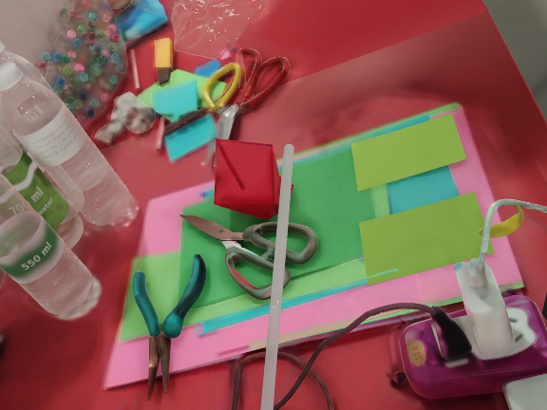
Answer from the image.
**Question:** What is the distance between the camera and pixel [142, 279] (centimeters)? Digits only.
**Answer:** 68.2

**Question:** Compute the depth of pixel [160, 232] in camera coordinates. [centimeters] Digits only.
**Answer:** 75.0

**Question:** Please report the distance between the lens and the white plug at [491, 331]. [centimeters] Digits only.
**Answer:** 43.8

**Question:** I need to know: is the red handled scissors at [258, 68] over 140 centimetres from the camera? Reply YES or NO.
**Answer:** NO

**Question:** What distance is pixel [26, 178] from the camera at (centimeters)? Digits only.
**Answer:** 73.1

**Question:** Which is at a greater distance from the camera, pixel [337, 386] or pixel [186, 108]?
**Answer:** pixel [186, 108]

